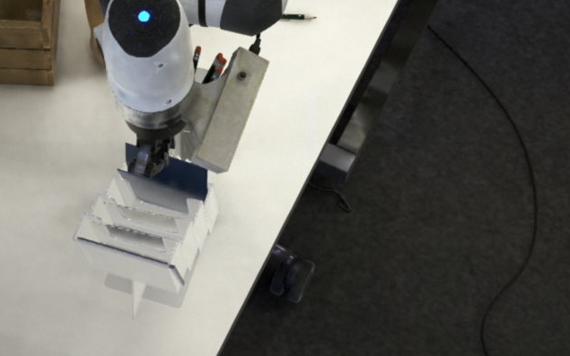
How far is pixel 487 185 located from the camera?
3.003 m

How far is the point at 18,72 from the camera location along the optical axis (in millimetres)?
2157

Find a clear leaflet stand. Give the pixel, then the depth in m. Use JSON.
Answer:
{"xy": [192, 240], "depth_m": 1.937}

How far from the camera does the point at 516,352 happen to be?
9.358ft

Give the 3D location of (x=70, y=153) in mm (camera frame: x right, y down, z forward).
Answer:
(-274, -31, 2143)

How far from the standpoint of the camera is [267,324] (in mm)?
2845

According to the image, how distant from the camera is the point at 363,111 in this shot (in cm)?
295.0

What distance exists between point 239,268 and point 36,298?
0.824 ft

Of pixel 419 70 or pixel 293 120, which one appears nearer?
pixel 293 120

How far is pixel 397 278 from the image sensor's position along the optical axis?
114.29 inches

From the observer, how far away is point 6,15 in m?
2.141

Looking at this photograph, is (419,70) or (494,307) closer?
(494,307)

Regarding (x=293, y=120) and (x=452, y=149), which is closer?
(x=293, y=120)

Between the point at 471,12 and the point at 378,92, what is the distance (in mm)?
324

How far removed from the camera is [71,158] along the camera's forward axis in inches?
84.25

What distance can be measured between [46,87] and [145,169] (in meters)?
0.427

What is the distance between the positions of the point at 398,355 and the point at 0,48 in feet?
3.351

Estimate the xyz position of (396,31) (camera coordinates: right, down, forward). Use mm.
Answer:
(201, -265, 3036)
